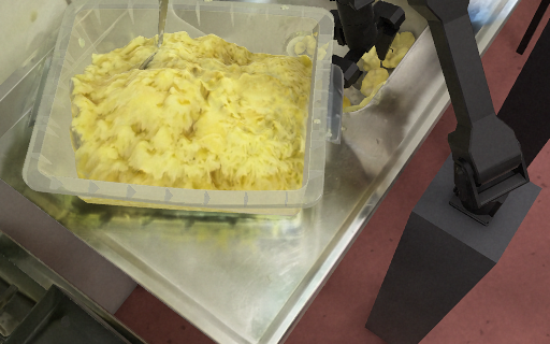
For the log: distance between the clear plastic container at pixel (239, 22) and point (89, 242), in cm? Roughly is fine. The estimated distance from point (89, 242) to the clear plastic container at pixel (239, 22) is 40 centimeters.
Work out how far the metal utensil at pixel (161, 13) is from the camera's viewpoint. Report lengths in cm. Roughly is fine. The metal utensil at pixel (161, 13) has a depth from the camera of 90 centimeters.
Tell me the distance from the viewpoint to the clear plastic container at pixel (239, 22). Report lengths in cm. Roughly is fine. In this image, the depth of the clear plastic container at pixel (239, 22) is roughly 94 centimeters.
